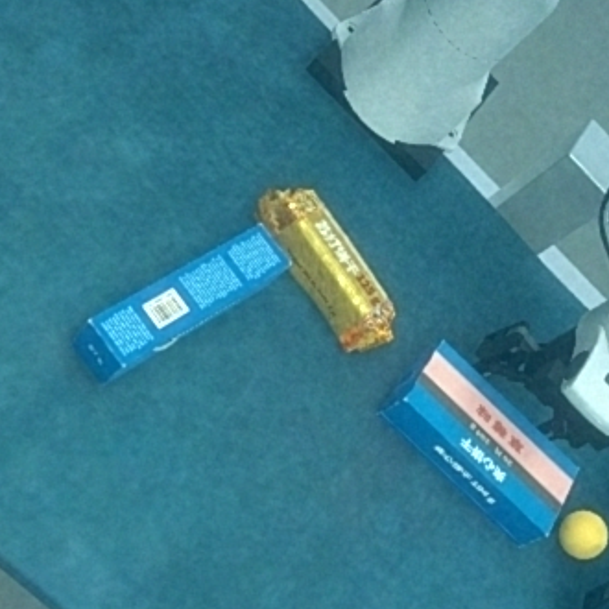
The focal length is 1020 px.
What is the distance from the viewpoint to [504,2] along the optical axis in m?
0.966

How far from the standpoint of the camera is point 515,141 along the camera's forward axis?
242.3cm

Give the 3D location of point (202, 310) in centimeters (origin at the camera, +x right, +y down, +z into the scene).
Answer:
(-8.7, 0.6, 88.8)

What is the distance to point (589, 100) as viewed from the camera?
8.644ft

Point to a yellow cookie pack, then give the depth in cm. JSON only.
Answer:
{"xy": [329, 262], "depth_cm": 98.0}

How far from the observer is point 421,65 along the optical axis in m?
1.057

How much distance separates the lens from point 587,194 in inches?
51.32

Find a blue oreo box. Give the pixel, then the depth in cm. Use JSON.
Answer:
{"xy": [155, 322], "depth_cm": 86.2}

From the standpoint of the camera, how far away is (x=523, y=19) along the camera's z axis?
0.984m

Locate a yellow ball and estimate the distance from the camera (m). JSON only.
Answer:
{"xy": [585, 528], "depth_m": 1.015}

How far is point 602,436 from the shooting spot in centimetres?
89.1

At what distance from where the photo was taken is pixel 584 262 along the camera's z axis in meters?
2.375

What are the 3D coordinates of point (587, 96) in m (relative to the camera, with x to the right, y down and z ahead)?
(0.730, -0.531, 2.637)
